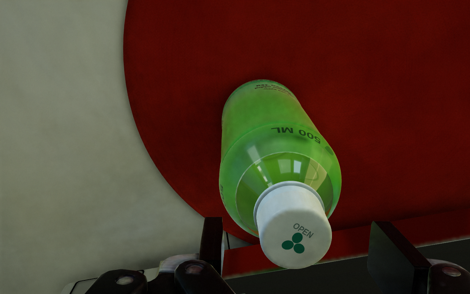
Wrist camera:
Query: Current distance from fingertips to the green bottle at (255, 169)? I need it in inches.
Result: I'd put it at 1.6 in.
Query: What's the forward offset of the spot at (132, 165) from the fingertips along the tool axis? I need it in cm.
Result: 21.5 cm forward.
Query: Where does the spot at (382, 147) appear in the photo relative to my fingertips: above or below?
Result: The spot at (382, 147) appears above the fingertips in the photo.
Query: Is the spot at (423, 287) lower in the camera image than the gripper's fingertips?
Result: Yes.
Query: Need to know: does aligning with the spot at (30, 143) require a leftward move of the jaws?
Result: Yes
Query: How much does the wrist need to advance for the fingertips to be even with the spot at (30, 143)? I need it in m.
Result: About 0.213 m.
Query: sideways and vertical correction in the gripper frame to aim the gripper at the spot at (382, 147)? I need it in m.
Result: Move 0.112 m right and 0.014 m down.
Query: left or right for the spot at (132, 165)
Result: Easy: left.
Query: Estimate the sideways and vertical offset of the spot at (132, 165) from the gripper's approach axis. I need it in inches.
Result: Go 4.6 in left and 1.2 in down.
